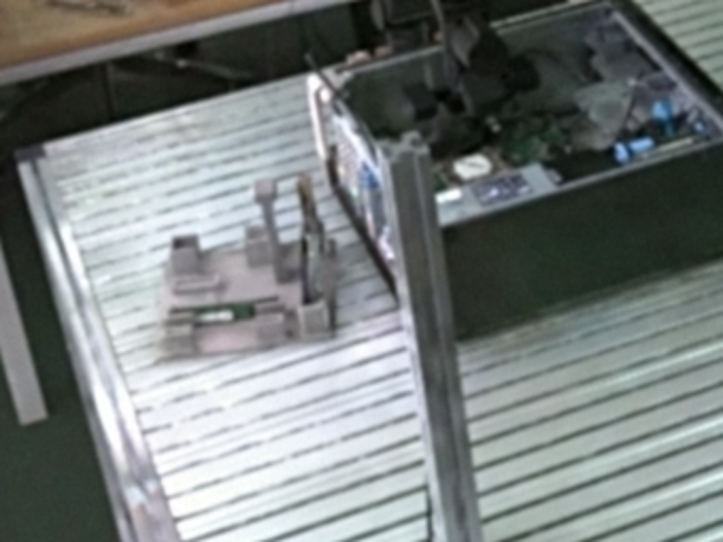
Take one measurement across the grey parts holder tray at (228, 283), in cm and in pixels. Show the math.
Actual span: about 21.8 cm
Edge pixels: (163, 277), (335, 254)
Span in the image = sqrt((335 - 163)^2 + (277 - 254)^2) = 174 px
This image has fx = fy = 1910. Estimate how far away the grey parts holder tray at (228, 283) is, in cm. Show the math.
Distance from the camera = focal length * actual span / span in the image = 1910 * 21.8 / 174 = 239.3 cm
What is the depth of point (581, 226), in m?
2.282
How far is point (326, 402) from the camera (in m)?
2.211
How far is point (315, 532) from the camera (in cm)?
202.9
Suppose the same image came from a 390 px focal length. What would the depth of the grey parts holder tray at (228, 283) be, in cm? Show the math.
Distance from the camera = focal length * actual span / span in the image = 390 * 21.8 / 174 = 48.9 cm
